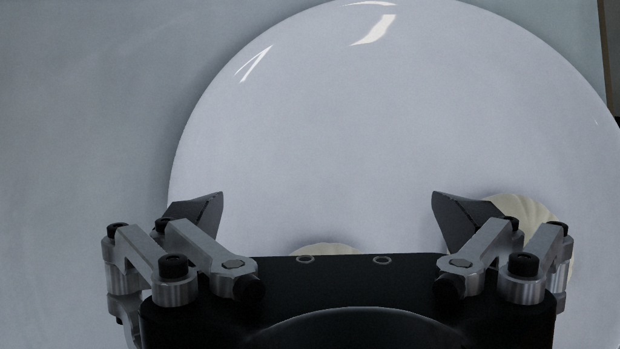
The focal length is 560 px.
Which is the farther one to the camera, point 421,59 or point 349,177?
point 421,59

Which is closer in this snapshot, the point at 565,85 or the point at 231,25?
the point at 565,85

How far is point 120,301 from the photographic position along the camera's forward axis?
159mm

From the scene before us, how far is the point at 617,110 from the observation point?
1.115 metres

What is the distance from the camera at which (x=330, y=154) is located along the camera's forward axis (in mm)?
394

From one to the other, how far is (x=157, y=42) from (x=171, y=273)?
34.3 cm

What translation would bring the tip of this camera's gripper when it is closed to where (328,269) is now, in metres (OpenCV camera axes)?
(-0.003, 0.016, -0.099)

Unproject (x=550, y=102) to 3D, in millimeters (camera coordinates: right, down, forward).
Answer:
(172, -52, 398)

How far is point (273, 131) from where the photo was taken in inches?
15.67

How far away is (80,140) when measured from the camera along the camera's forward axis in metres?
0.403

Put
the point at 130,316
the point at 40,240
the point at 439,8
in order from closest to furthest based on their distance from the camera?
the point at 130,316, the point at 40,240, the point at 439,8

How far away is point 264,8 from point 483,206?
0.298 meters

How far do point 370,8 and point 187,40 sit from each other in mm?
141

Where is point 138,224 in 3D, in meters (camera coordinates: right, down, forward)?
(-0.118, 0.034, 0.385)

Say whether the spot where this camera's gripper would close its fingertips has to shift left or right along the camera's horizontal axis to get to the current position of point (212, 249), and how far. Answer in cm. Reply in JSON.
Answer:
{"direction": "left", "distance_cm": 3.1}

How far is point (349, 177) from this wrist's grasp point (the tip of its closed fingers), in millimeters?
151

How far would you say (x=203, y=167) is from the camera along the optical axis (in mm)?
379

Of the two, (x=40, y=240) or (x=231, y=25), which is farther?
(x=231, y=25)

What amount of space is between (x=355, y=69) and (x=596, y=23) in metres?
0.194

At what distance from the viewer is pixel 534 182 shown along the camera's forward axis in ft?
1.273

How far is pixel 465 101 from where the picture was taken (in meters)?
0.406

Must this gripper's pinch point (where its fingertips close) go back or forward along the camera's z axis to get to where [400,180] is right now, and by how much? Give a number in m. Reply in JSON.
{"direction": "forward", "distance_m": 0.149}

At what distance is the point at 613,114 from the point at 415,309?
38.3 cm

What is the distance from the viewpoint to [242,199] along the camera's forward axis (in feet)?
1.255

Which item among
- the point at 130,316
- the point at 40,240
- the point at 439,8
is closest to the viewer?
the point at 130,316

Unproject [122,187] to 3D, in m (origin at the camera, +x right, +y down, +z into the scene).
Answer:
(-0.132, 0.009, 0.393)

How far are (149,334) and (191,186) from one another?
258 millimetres
